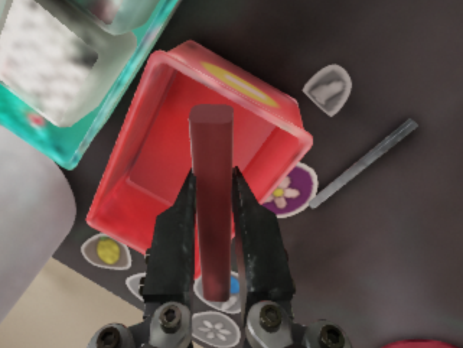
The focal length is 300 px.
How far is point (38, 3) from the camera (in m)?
0.152
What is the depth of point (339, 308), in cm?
28.2
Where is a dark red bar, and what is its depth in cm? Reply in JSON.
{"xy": [214, 198], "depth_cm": 12.6}
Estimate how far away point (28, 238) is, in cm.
22.3
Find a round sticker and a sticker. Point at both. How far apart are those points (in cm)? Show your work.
Round sticker: at (95, 249), depth ≈ 31.5 cm
Sticker: at (221, 325), depth ≈ 33.4 cm
Gap in the image plane ≈ 16.3 cm
Depth gap = 33.4 - 31.5 = 1.9 cm
Total distance = √(gap in the image plane² + depth gap²) = √(16.3² + 1.9²) = 16.4 cm
